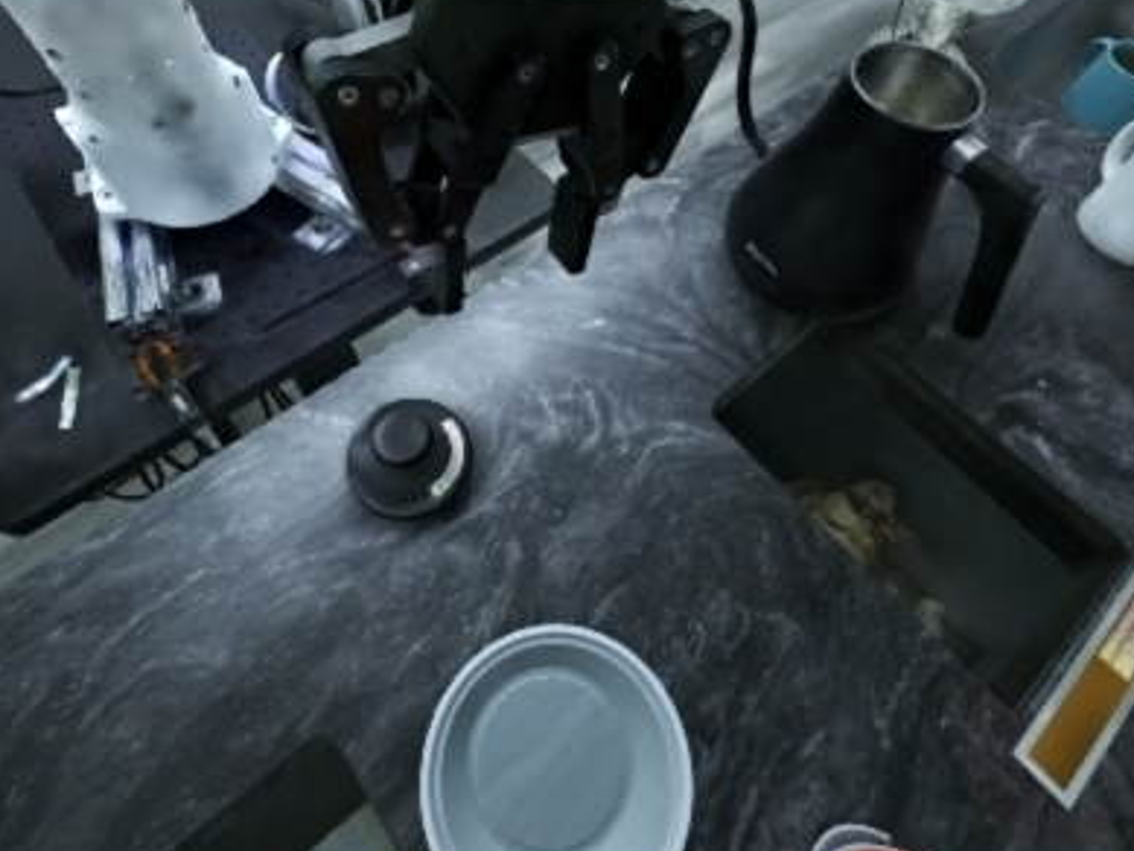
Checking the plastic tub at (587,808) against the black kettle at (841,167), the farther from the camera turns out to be the black kettle.
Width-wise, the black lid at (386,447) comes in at 8.0 centimetres.
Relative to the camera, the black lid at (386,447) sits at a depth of 37.1 centimetres.
